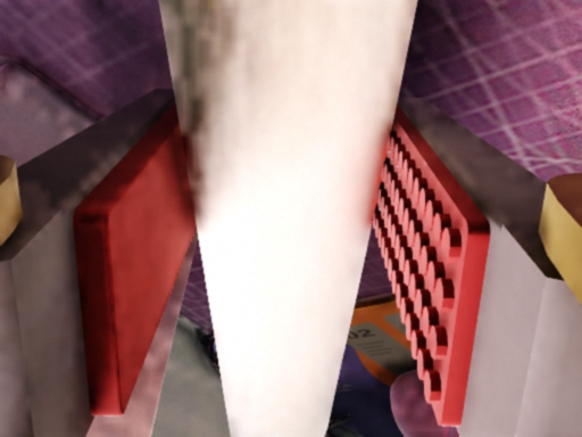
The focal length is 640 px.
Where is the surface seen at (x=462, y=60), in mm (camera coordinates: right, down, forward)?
(44, -40, 165)

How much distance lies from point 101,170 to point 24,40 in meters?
0.140

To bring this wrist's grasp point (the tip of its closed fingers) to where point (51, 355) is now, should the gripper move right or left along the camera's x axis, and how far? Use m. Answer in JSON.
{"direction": "left", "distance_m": 0.018}

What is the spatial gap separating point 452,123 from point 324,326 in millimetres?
50

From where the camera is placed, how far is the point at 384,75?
7.8cm

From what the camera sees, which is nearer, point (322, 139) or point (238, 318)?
point (322, 139)

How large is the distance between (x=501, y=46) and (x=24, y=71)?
134mm

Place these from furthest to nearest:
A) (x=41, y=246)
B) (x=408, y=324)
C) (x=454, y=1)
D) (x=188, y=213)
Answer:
1. (x=454, y=1)
2. (x=188, y=213)
3. (x=408, y=324)
4. (x=41, y=246)

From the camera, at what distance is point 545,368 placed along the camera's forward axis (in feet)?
0.148

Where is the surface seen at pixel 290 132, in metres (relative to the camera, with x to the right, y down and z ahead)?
(0.000, -0.010, 0.076)

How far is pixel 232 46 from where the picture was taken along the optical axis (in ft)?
0.215

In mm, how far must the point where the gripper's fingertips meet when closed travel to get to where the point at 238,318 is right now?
29

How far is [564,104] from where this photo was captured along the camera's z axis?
17.1 cm

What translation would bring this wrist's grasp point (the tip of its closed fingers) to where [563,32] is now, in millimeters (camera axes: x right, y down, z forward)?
(66, -35, 44)

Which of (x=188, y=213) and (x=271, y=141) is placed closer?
(x=271, y=141)

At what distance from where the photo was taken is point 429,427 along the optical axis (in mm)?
311

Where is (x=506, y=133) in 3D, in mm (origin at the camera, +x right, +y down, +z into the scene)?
(62, -24, 184)

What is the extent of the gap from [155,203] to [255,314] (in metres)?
0.043

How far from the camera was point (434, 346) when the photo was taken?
6.1cm

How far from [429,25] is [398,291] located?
96 mm

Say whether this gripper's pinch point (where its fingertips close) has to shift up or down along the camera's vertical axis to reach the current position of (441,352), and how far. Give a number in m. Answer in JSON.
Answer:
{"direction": "down", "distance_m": 0.022}

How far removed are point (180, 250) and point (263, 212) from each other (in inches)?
0.56

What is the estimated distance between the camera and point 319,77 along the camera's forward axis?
0.070 m

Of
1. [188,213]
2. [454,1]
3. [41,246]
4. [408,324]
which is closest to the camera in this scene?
[41,246]

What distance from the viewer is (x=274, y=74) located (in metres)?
0.068

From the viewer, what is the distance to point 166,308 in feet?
0.666

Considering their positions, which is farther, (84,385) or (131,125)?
(131,125)
